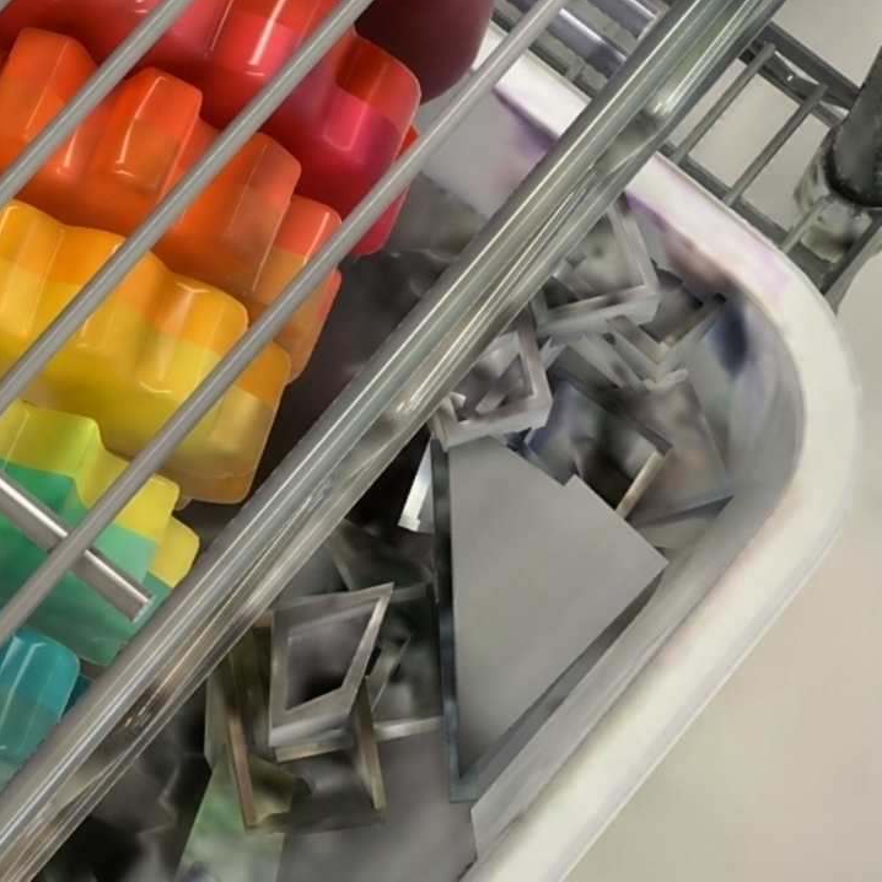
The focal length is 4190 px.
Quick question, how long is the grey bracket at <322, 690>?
3.4 cm
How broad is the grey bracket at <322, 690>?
2.4 cm
